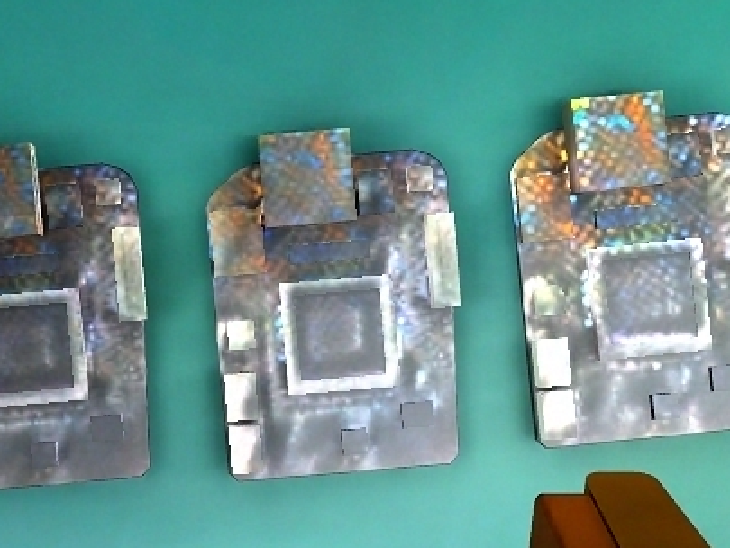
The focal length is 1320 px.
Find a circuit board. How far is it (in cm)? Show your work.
Location: (638, 363)
Endpoints: (628, 93), (662, 436)
Size in the image = √((662 − 628)² + (436 − 93)²) = 345 px
Physical size ≈ 5.5 cm
Distance from the camera = focal length × physical size ÷ size in the image = 1320 × 5.5 ÷ 345 = 21.0 cm
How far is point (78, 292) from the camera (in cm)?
21.2
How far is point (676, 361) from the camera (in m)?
0.214
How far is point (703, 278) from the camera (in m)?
0.211
